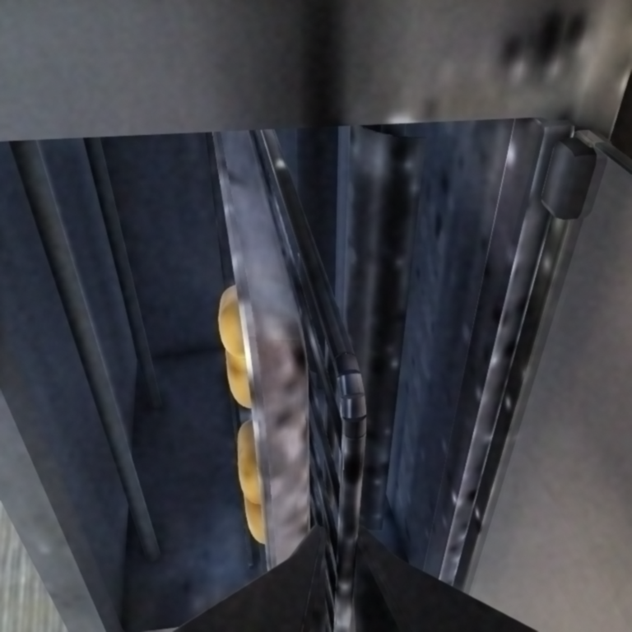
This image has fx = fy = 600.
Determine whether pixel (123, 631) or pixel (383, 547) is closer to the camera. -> pixel (383, 547)
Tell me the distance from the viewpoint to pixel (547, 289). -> ~0.178 m
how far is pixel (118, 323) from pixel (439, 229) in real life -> ~0.277 m
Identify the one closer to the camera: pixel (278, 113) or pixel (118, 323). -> pixel (278, 113)
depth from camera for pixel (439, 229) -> ~0.251 m
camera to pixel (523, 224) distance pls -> ~0.172 m
